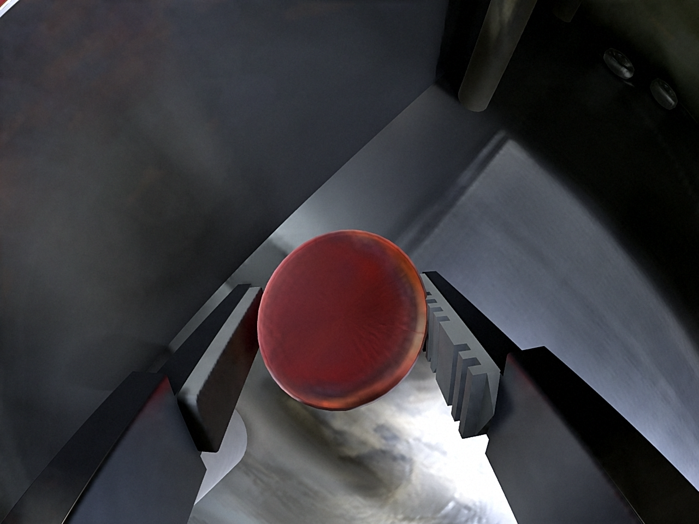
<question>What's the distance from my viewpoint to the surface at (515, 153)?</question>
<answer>0.196 m or so.</answer>
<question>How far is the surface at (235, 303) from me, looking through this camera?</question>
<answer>0.068 m from the camera.</answer>
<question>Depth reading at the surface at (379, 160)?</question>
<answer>Estimated at 0.192 m.</answer>
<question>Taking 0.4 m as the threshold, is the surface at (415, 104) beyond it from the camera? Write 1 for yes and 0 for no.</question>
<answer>0</answer>
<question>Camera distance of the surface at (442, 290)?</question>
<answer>Approximately 0.068 m.</answer>
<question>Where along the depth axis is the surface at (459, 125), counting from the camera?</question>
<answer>The depth is 0.201 m.</answer>
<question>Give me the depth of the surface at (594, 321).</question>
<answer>0.166 m from the camera.</answer>
